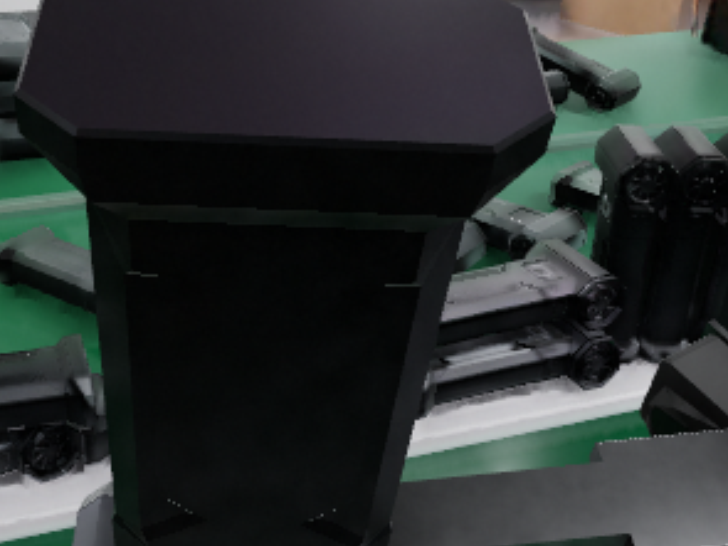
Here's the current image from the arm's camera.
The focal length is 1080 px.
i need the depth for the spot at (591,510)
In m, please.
Approximately 0.218 metres

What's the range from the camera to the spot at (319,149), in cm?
Approximately 12.0 centimetres

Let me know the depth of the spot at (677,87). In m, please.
Approximately 1.386 metres

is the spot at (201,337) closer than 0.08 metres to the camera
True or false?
False

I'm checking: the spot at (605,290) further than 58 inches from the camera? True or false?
False

